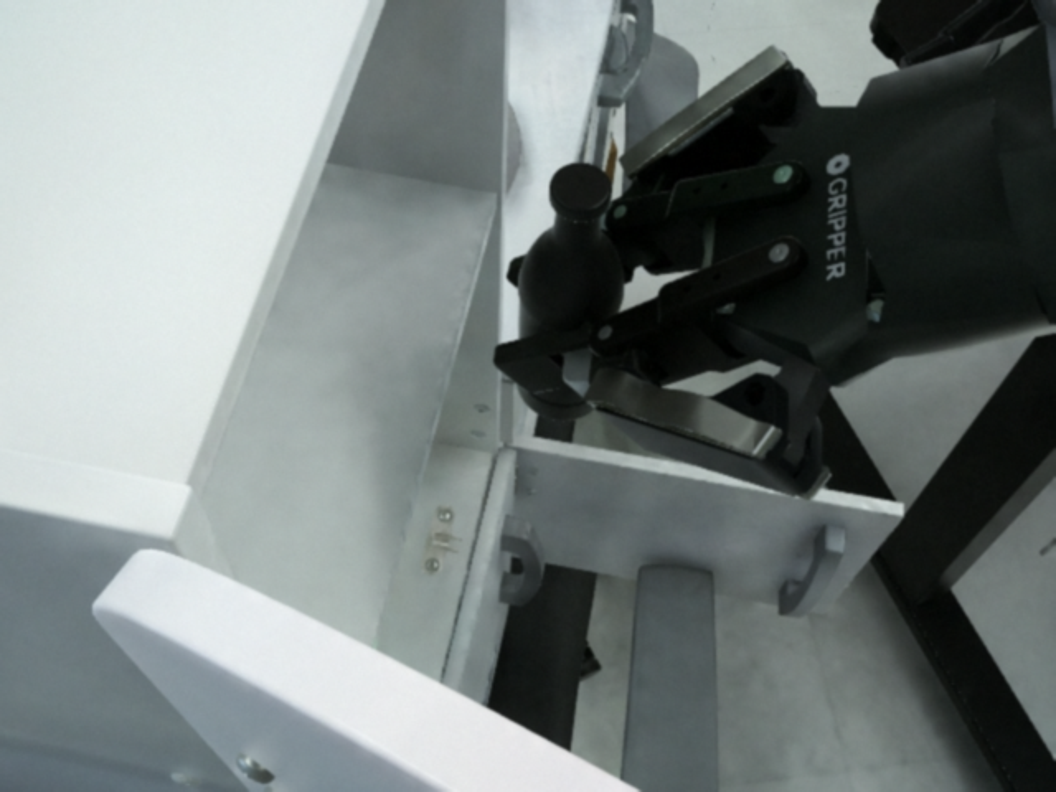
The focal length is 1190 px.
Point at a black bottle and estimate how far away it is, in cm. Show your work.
Pixel: (575, 256)
Opposite edges: (528, 250), (616, 250)
Size in the image = 616 - 528 = 88 px
Actual size ≈ 2.6 cm
Depth = focal length × actual size / size in the image = 1190 × 2.6 / 88 = 35.2 cm
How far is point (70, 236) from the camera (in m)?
0.203
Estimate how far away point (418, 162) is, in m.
0.483
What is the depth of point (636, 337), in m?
0.333
